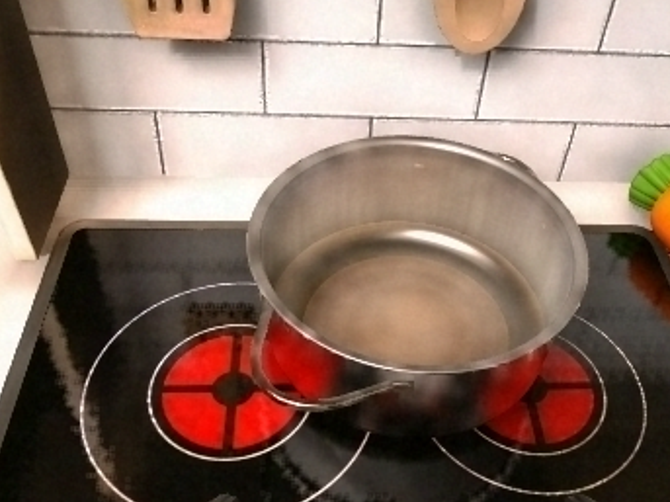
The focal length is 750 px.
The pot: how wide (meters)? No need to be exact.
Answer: 0.11
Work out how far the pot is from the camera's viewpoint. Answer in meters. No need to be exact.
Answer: 0.34
